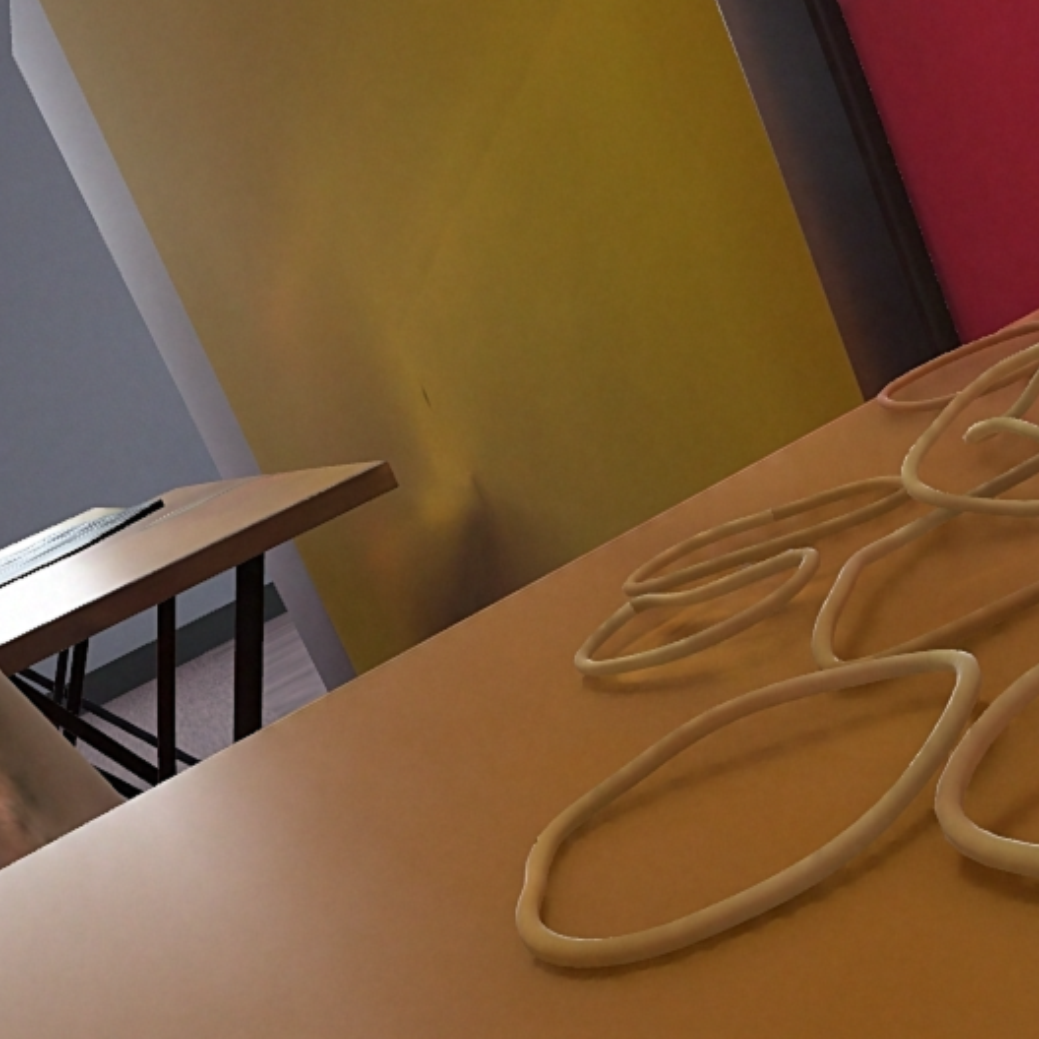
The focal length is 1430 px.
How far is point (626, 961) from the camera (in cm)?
9.4
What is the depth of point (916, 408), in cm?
22.8
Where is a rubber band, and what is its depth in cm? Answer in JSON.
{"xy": [723, 917], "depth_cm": 9.3}
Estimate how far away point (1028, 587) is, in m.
0.13
